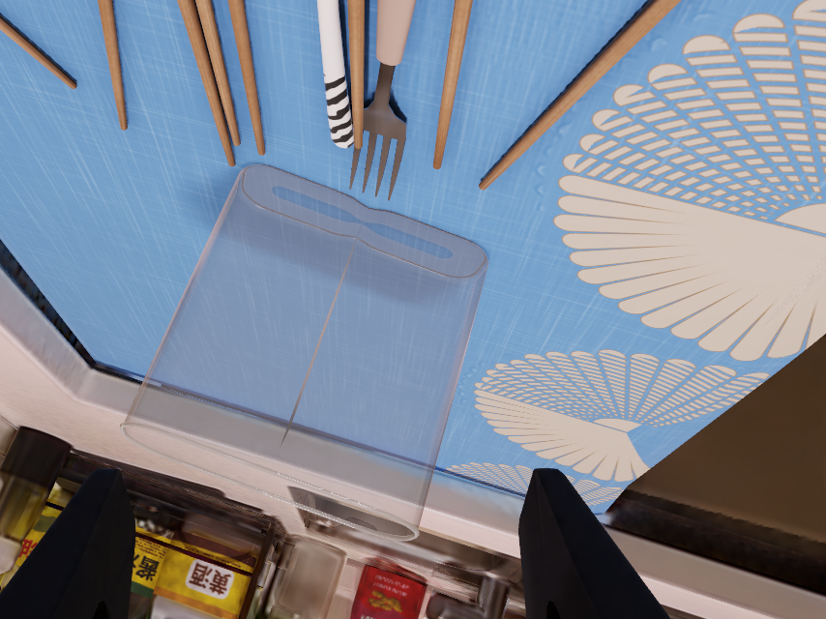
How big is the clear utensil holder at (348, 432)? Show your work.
Actual size ≈ 15.3 cm
Opposite edges: (264, 494), (371, 208)
Apparent size = √((371 - 264)² + (494 - 208)²) = 305 px
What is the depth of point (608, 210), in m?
0.36
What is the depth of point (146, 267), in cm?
60.2
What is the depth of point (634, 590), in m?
0.08
